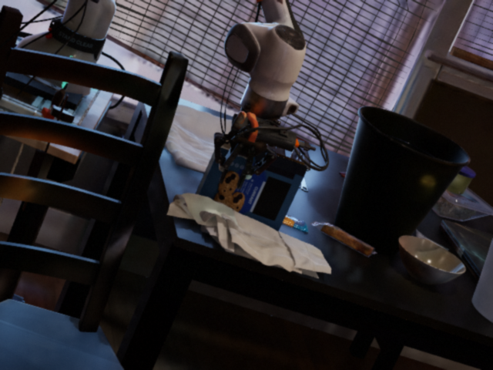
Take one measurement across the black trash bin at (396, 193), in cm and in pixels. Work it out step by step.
Actual size ~ 22.1 cm
Edges: (350, 155), (432, 208)
Size in pixels = sqrt((432 - 350)**2 + (208 - 155)**2) = 98 px
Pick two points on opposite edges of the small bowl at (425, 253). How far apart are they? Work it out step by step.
Actual size ~ 14.2 cm
Edges: (399, 248), (456, 277)
Size in pixels = sqrt((456 - 399)**2 + (277 - 248)**2) = 64 px
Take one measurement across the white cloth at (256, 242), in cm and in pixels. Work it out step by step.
Actual size ~ 28.2 cm
Edges: (200, 217), (324, 272)
Size in pixels = sqrt((324 - 200)**2 + (272 - 217)**2) = 136 px
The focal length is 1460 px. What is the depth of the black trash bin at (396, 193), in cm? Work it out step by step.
Depth = focal length * actual size / size in pixels = 1460 * 22.1 / 98 = 329.2 cm
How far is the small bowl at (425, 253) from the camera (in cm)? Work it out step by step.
Depth = focal length * actual size / size in pixels = 1460 * 14.2 / 64 = 323.9 cm
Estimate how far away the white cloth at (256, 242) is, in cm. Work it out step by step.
Depth = focal length * actual size / size in pixels = 1460 * 28.2 / 136 = 302.7 cm
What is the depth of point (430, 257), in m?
3.356
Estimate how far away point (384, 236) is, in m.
3.309
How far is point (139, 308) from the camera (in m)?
3.099
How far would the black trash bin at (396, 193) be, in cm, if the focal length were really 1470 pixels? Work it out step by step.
Depth = focal length * actual size / size in pixels = 1470 * 22.1 / 98 = 331.5 cm
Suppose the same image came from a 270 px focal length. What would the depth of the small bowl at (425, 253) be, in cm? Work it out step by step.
Depth = focal length * actual size / size in pixels = 270 * 14.2 / 64 = 59.9 cm
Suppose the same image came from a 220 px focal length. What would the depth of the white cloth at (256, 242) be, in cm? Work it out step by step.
Depth = focal length * actual size / size in pixels = 220 * 28.2 / 136 = 45.6 cm
